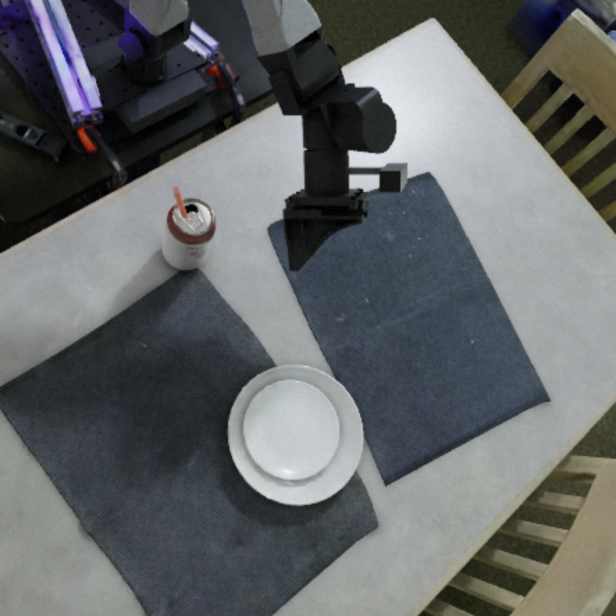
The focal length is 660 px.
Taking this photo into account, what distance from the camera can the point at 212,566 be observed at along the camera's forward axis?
2.822 feet

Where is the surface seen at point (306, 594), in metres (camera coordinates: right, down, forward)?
(-0.002, 0.385, 0.883)

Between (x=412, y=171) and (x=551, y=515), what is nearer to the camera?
(x=412, y=171)

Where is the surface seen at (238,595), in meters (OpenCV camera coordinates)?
(-0.091, 0.375, 0.858)

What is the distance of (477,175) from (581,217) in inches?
8.59

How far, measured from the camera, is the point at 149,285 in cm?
95.8

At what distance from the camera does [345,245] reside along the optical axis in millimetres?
1064

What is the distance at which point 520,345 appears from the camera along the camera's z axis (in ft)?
3.592

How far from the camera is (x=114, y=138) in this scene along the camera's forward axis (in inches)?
40.34

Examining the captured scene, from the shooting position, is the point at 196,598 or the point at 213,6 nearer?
the point at 196,598

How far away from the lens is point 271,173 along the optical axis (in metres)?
1.072

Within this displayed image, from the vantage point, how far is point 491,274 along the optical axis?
1.127 metres

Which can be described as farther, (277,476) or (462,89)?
(462,89)

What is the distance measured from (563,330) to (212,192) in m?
0.637

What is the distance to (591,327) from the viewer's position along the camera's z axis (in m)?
1.150

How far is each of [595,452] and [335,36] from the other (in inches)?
60.53

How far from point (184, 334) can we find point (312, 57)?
1.372ft
